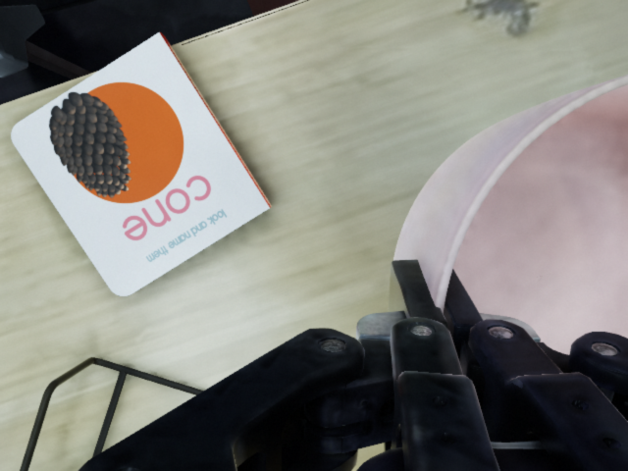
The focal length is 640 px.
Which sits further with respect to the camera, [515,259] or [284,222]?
[284,222]

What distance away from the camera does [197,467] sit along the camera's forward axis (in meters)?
0.09

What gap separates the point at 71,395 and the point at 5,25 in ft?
0.86

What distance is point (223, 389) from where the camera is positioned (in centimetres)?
10.6

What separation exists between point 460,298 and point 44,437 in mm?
276

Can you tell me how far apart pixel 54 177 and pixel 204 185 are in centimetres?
7.3

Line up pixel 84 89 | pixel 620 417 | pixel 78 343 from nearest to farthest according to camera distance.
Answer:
pixel 620 417, pixel 84 89, pixel 78 343

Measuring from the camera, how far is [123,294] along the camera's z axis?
0.32 meters

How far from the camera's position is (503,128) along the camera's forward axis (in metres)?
0.17

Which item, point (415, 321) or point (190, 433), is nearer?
point (190, 433)

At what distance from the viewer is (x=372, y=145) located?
0.33 m

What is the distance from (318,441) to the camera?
12.3cm

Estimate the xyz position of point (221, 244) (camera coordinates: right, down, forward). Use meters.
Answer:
(-0.048, 0.005, 0.330)

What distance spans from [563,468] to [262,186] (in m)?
0.25

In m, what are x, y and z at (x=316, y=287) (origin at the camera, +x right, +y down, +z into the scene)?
(0.001, 0.027, 0.333)

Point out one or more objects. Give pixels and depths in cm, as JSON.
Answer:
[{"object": "white board book", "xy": [147, 215], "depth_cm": 31.4}, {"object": "black wire rack", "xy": [29, 452], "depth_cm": 28.6}]

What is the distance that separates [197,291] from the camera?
33.2 cm

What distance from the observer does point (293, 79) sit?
323mm
